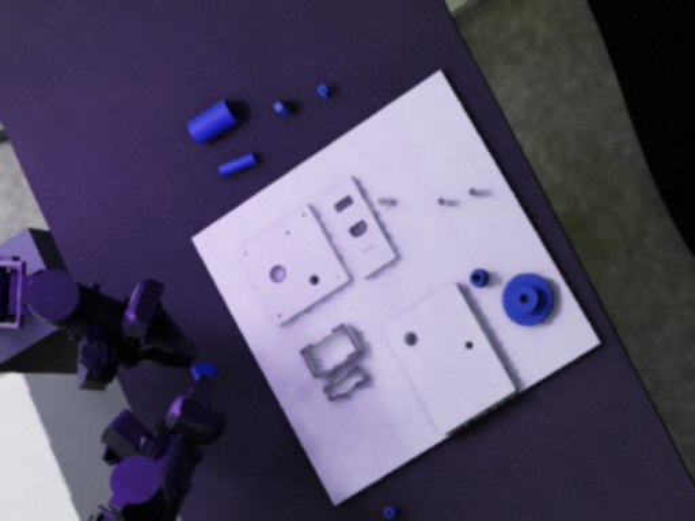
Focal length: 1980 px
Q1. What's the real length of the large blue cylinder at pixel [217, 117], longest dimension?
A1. My estimate is 0.07 meters.

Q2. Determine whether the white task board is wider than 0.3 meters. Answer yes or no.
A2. Yes

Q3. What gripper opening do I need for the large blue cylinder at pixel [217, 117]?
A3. roughly 0.03 meters

